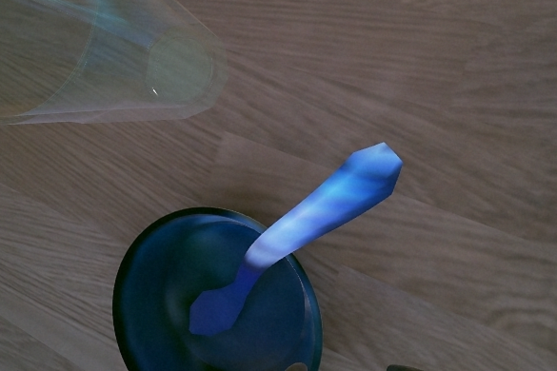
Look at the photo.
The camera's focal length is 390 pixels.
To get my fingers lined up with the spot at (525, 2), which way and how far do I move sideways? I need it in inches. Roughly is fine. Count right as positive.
+4
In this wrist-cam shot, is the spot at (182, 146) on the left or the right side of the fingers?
left
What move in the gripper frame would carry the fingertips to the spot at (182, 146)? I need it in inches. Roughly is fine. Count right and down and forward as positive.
-3, -4, +4
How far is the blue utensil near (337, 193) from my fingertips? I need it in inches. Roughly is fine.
3
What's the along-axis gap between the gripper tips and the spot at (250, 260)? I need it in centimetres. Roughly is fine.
7
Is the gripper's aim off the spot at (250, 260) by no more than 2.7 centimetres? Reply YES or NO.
NO
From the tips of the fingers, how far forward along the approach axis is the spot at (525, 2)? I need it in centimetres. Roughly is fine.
4
